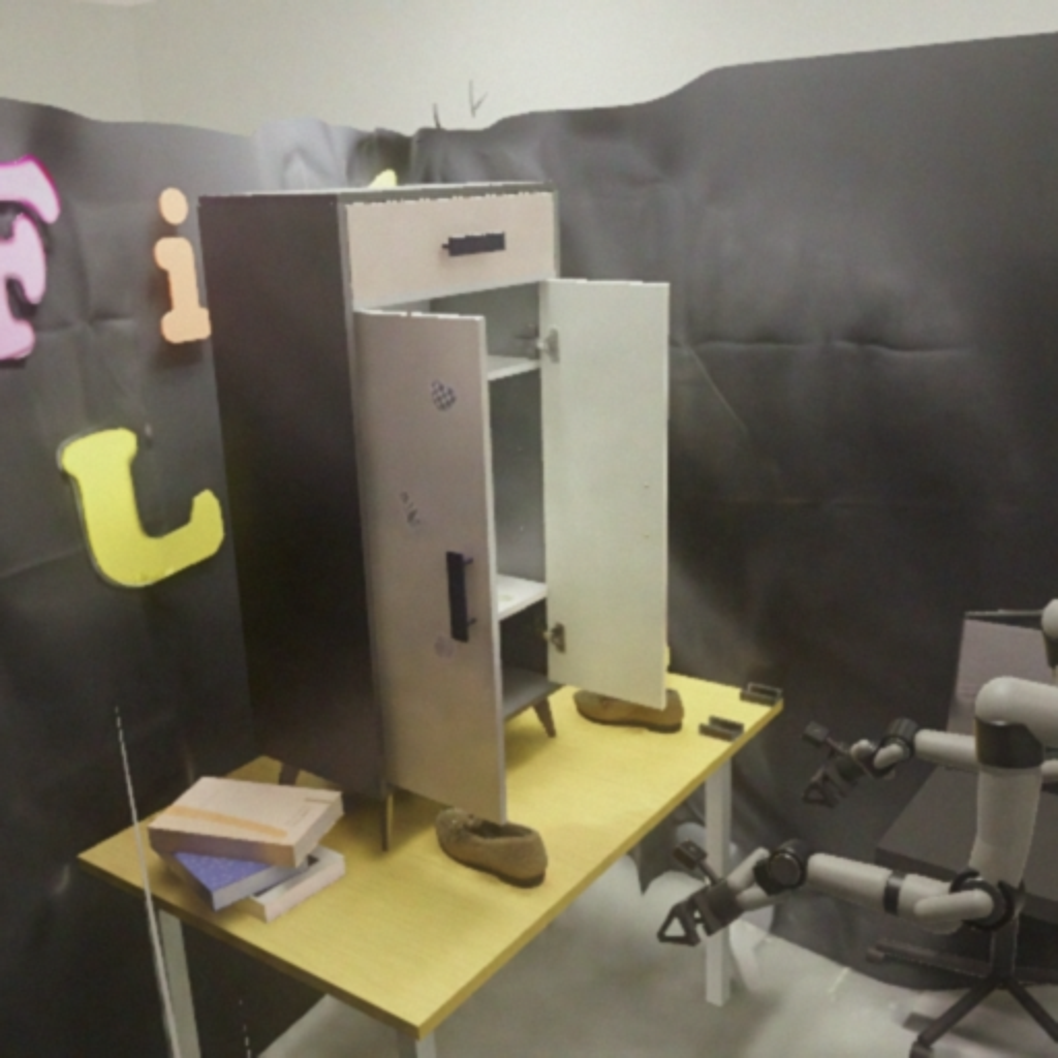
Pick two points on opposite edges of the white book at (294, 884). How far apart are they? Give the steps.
Real span ≈ 17.3 cm
Opposite edges: (252, 915), (339, 853)
Span in pixels = √((339 - 252)² + (915 - 853)²) = 107 px
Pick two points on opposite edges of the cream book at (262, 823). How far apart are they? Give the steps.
Real span ≈ 28.1 cm
Opposite edges: (163, 812), (328, 831)
Span in pixels = √((328 - 163)² + (831 - 812)²) = 166 px
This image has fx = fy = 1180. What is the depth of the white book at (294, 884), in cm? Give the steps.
Depth = focal length · real span / span in pixels = 1180 · 17.3 / 107 = 190.8 cm
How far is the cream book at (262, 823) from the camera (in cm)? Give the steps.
Depth = focal length · real span / span in pixels = 1180 · 28.1 / 166 = 199.7 cm
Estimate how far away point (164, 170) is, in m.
2.131
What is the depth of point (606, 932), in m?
2.995
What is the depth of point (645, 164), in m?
2.851
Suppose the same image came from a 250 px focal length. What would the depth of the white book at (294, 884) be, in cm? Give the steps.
Depth = focal length · real span / span in pixels = 250 · 17.3 / 107 = 40.4 cm
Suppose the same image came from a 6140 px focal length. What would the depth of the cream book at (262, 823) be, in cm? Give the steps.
Depth = focal length · real span / span in pixels = 6140 · 28.1 / 166 = 1039.4 cm
